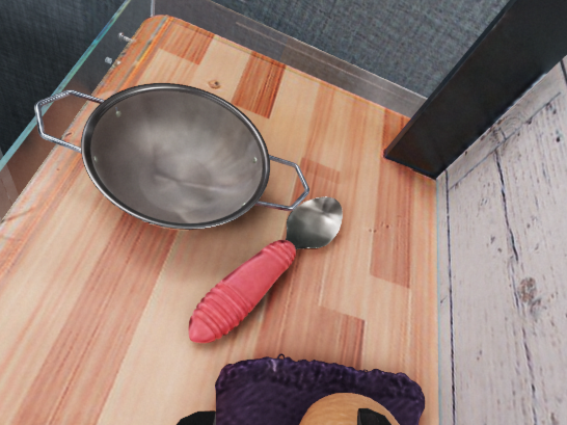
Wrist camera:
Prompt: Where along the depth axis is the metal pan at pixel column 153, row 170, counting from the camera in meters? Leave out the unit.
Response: 0.253

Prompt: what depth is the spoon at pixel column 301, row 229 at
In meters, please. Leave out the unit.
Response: 0.264

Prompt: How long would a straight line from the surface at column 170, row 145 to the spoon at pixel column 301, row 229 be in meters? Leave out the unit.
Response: 0.098

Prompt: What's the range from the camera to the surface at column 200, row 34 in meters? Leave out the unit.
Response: 0.333

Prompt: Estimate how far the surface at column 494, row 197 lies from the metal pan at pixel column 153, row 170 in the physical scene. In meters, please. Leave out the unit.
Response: 0.208

